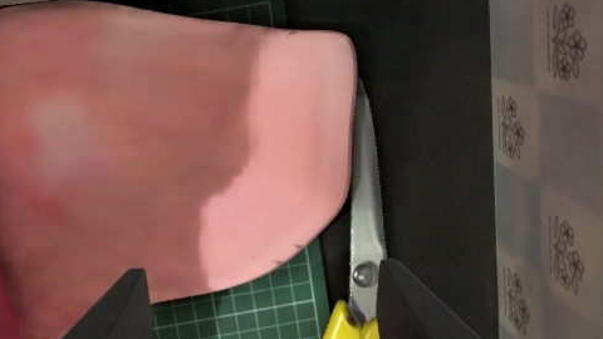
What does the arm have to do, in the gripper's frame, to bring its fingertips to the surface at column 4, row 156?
left 10.7cm / down 5.0cm / forward 12.5cm
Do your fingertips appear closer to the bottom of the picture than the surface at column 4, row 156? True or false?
true
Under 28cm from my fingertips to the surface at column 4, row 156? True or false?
true
